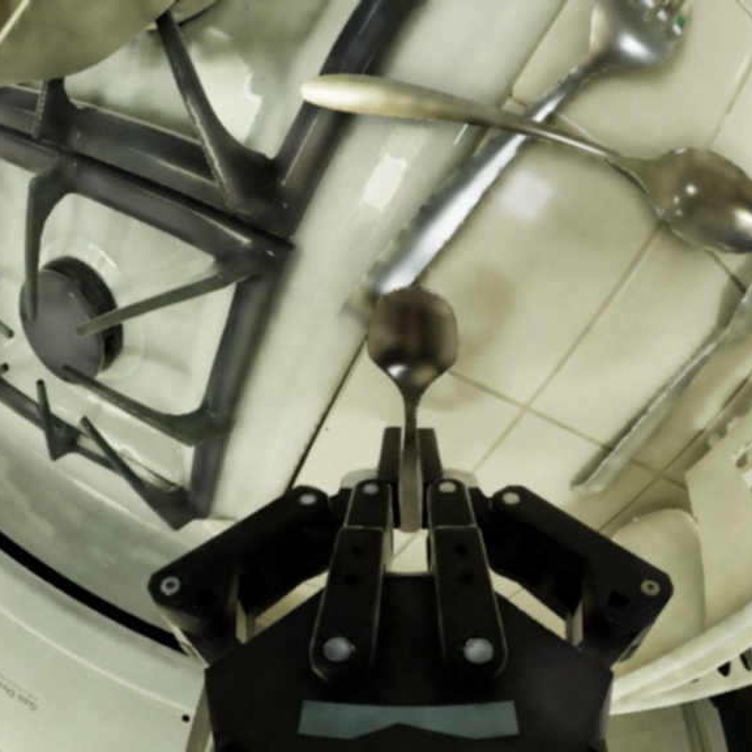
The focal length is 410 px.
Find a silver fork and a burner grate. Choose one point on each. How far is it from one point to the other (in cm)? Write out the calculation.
Silver fork: at (410, 251), depth ~ 14.3 cm
Burner grate: at (184, 169), depth ~ 13.4 cm
Gap across the image ~ 10.1 cm
Depth gap = 14.3 - 13.4 = 0.9 cm
Straight-line distance = sqrt(gap across the image**2 + depth gap**2) = sqrt(10.1**2 + 0.9**2) = 10.1 cm
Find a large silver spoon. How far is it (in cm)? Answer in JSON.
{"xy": [718, 193], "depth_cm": 12.2}
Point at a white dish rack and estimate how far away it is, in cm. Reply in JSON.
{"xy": [722, 555], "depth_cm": 14.6}
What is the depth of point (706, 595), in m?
0.141
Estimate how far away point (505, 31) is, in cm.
10.7
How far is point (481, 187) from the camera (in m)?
0.133
